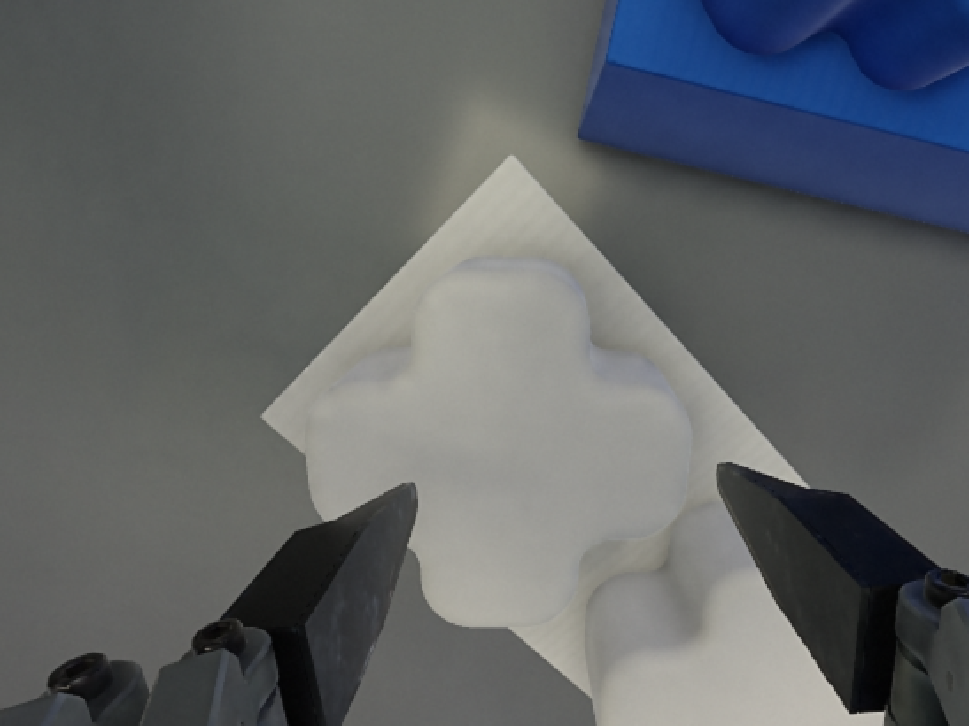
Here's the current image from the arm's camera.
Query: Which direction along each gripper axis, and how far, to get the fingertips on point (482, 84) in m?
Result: 0.041m left, 0.151m up, 0.249m forward.
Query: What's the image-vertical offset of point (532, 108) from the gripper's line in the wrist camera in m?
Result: 0.138m up.
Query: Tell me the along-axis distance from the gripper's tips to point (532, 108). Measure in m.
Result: 0.249m.
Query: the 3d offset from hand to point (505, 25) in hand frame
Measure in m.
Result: 0.026m left, 0.183m up, 0.249m forward.
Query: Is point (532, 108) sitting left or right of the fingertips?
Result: Left.
